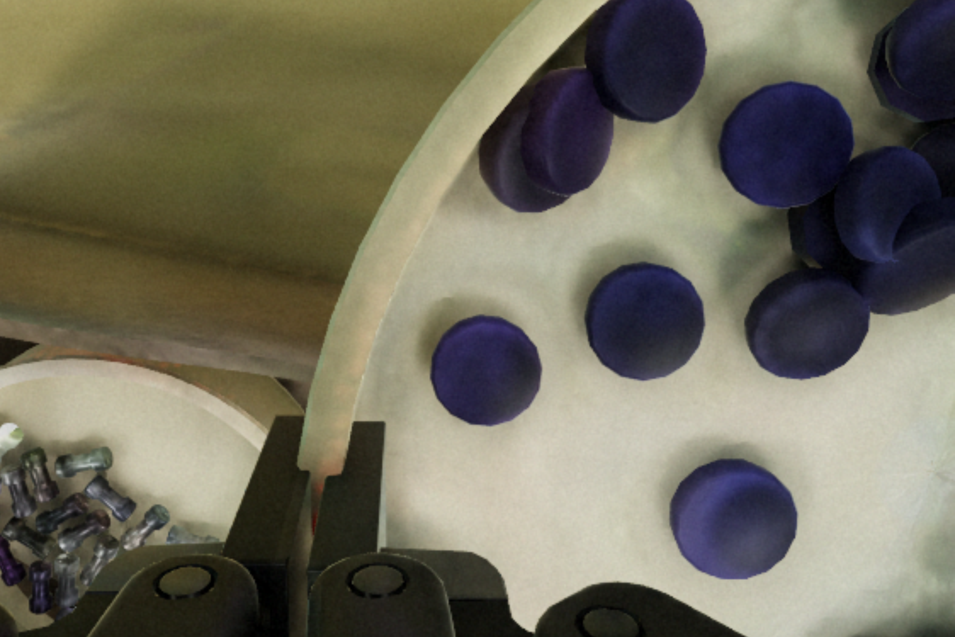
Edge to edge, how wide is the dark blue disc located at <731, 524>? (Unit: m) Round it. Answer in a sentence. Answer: To fit around the dark blue disc located at <731, 524>, the fingers should spread 0.02 meters.
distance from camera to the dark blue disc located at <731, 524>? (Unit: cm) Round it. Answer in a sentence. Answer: Along the camera's viewing axis, the dark blue disc located at <731, 524> is 12 centimeters out.
